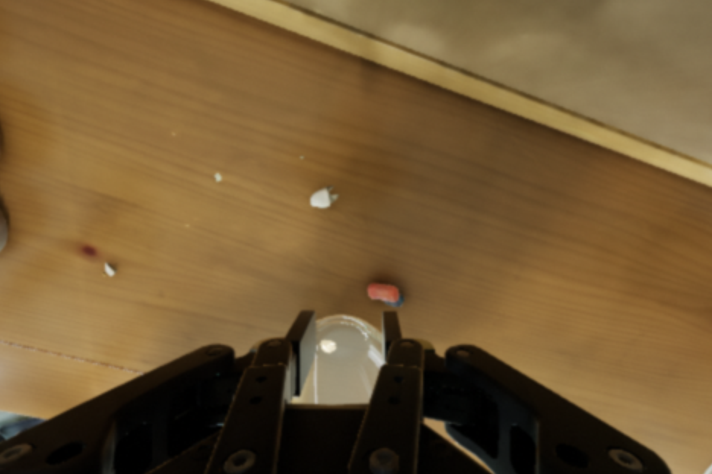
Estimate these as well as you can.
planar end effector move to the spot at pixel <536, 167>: right: 132 mm, up: 89 mm
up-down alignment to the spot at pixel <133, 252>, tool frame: up: 26 mm
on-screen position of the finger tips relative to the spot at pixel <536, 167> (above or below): below
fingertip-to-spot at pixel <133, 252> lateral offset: left: 167 mm
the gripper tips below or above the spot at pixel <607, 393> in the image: above
